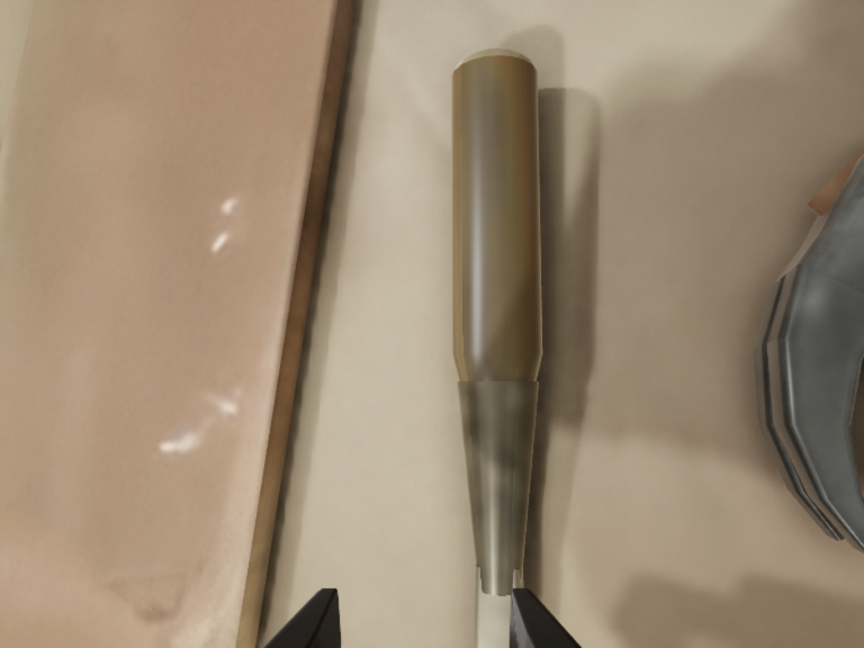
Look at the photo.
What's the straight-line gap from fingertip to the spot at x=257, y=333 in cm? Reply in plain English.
The distance from the fingertips to the spot at x=257, y=333 is 10.0 centimeters.
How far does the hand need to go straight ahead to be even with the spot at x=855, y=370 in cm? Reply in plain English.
The spot at x=855, y=370 lies ahead of the gripper tips, along the gripper axis, by 2.9 centimeters.
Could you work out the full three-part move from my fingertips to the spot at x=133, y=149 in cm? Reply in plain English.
The fingertips will meet the spot at x=133, y=149 after a gripper-frame move of 9.6 centimeters to the left, 7.4 centimeters up and 12.3 centimeters forward.
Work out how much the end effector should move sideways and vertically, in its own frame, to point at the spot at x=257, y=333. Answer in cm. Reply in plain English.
To line the gripper up with the spot at x=257, y=333 in its own frame, it should move 4.9 centimeters to the left and 2.4 centimeters up.
